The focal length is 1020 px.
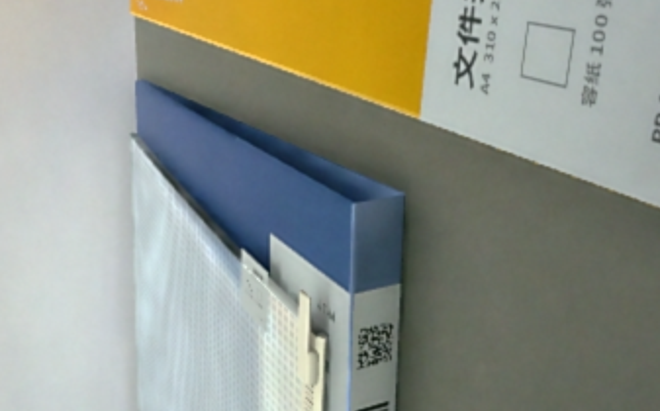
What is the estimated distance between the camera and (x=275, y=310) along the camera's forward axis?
0.290 metres

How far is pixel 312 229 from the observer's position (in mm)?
269

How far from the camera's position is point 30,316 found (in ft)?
1.613

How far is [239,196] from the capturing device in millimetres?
324

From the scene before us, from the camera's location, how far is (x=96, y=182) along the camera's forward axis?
0.494 m

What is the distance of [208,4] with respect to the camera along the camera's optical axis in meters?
0.310

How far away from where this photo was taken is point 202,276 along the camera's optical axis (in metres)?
0.359

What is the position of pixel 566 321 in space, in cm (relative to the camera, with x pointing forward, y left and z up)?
(20.3, -4.4, -2.3)

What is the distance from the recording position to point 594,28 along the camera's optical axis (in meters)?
0.160

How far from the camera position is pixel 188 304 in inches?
15.10

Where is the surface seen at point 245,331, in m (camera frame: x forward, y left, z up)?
(0.316, 0.026, -0.039)

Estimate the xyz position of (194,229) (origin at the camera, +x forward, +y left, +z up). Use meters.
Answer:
(0.364, 0.049, -0.009)
